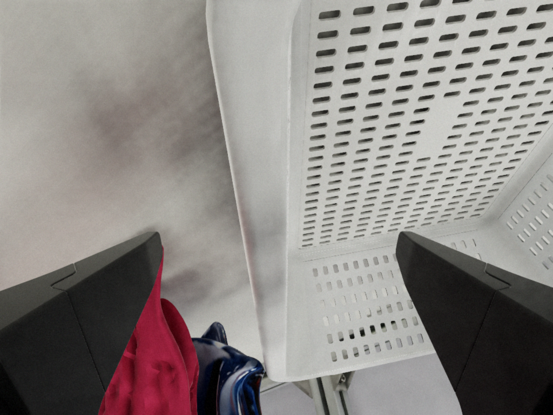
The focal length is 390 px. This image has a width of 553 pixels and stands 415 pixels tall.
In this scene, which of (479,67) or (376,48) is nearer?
(376,48)

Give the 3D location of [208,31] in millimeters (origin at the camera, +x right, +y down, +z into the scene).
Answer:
(-13, -33, 73)

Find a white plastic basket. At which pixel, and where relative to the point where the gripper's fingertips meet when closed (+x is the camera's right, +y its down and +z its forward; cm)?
[274, 141], offset (-0.1, -2.7, -5.1)

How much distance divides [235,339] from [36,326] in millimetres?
497

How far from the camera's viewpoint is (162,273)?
0.355 meters

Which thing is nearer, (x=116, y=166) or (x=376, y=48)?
(x=376, y=48)

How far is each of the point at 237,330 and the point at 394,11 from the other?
44.0 cm

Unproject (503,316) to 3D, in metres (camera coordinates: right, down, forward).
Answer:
(0.050, 0.024, 0.084)

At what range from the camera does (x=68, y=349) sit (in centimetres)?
8.8

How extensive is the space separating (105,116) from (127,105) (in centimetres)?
1.4

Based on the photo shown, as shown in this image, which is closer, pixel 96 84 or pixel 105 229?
pixel 96 84

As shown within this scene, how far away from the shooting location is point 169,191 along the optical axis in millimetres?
266

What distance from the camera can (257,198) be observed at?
10.7 centimetres

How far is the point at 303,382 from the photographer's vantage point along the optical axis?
0.609 metres

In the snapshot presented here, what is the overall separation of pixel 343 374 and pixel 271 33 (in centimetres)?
60.2

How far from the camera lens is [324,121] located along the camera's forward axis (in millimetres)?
226

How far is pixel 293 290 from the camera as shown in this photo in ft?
1.105

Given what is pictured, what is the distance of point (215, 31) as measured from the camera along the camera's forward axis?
2.69 inches
